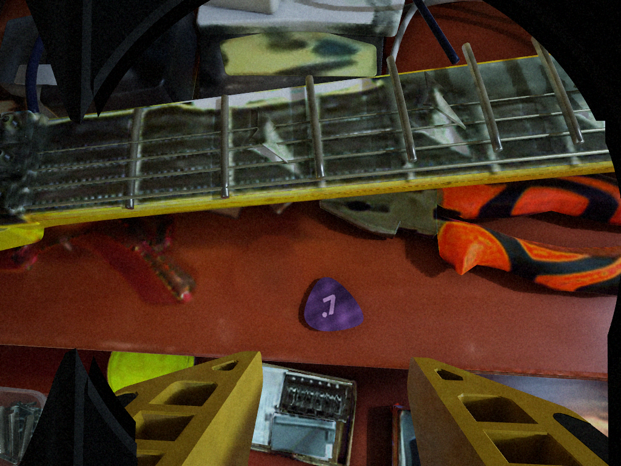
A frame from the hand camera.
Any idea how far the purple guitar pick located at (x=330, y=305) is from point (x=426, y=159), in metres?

Best guess: 0.076 m.

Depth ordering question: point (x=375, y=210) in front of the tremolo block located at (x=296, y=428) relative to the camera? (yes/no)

yes

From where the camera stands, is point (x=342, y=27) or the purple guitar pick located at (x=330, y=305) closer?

The closer one is the purple guitar pick located at (x=330, y=305).

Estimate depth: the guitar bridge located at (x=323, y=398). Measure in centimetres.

About 36.7 cm.

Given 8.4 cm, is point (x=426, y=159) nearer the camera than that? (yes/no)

no

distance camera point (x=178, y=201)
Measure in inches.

4.4 in.

